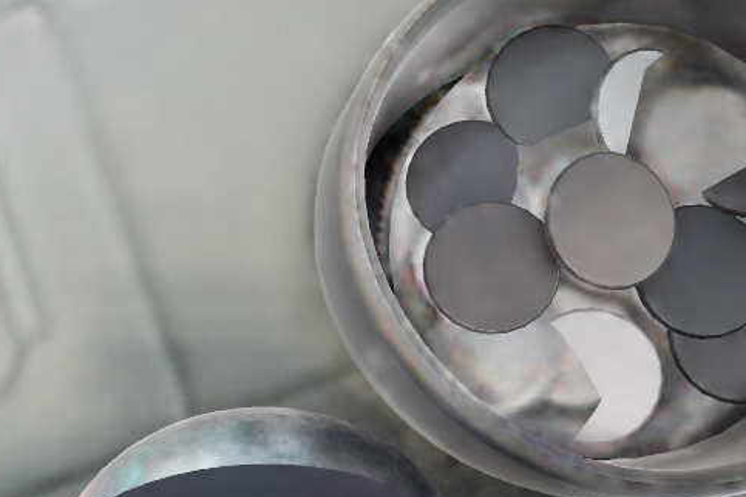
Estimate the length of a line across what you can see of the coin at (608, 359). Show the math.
Actual span: about 2.2 cm
Opposite edges: (598, 308), (624, 438)
Span in the image = sqrt((624 - 598)^2 + (438 - 308)^2) = 133 px
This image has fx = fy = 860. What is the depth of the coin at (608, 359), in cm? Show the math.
Depth = focal length * actual span / span in the image = 860 * 2.2 / 133 = 14.2 cm
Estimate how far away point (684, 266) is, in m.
0.148
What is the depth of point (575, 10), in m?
0.160
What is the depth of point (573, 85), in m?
0.155
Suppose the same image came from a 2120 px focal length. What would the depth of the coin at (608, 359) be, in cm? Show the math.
Depth = focal length * actual span / span in the image = 2120 * 2.2 / 133 = 35.1 cm
